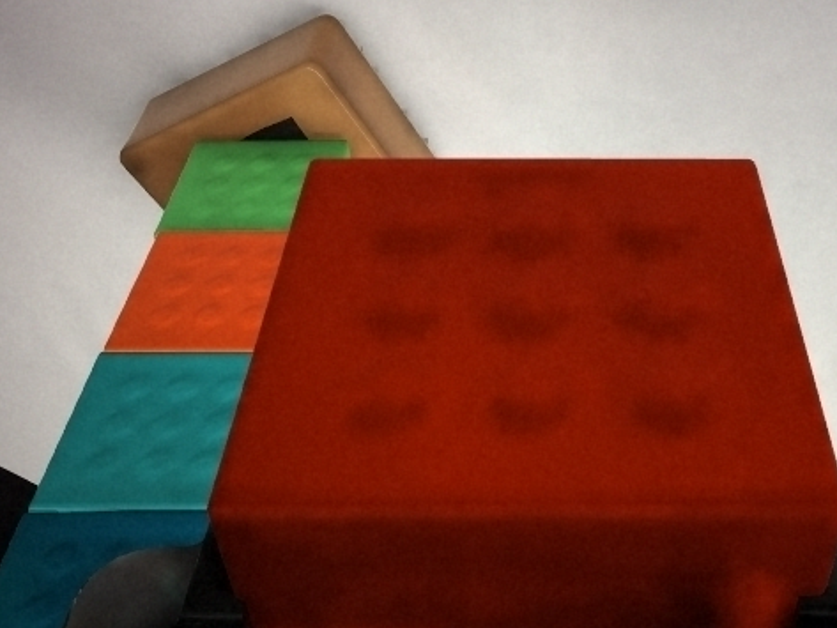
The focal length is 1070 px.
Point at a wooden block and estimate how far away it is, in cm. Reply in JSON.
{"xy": [273, 92], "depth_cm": 36.3}
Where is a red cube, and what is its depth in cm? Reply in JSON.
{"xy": [627, 467], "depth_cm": 9.2}
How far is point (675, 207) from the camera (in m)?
0.120
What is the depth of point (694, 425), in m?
0.096
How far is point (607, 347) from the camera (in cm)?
10.4
